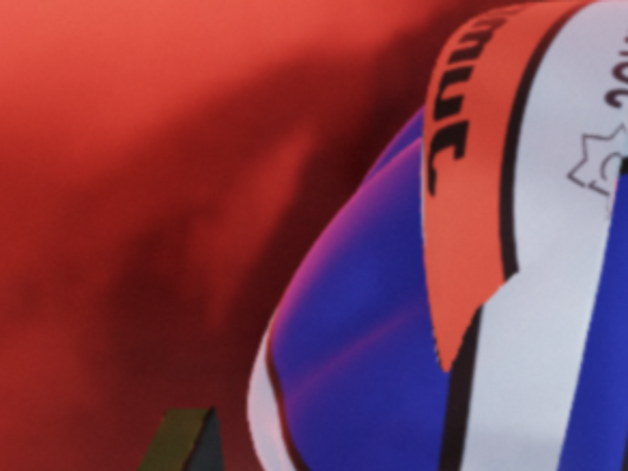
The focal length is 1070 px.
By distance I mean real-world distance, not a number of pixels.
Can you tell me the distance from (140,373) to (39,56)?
7.8 cm

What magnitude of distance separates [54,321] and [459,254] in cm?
7.8

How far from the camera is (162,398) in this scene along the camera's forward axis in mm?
241

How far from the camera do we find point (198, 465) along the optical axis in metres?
0.178

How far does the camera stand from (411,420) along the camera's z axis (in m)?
0.181

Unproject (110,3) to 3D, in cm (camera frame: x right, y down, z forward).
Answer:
(-3.3, -3.8, 18.5)

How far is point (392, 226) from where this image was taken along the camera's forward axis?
7.86 inches

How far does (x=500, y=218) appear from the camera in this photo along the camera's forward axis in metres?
0.184

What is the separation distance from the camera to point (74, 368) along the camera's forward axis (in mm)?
217

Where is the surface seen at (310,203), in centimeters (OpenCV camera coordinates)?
(0.0, -0.7, 24.9)

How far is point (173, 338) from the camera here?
9.23 inches

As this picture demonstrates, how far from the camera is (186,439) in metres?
0.181

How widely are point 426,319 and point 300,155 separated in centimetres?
6.7

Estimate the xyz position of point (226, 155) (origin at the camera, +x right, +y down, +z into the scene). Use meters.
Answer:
(-0.017, -0.016, 0.221)

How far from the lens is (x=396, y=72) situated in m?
0.250

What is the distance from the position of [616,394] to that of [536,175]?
13.1cm
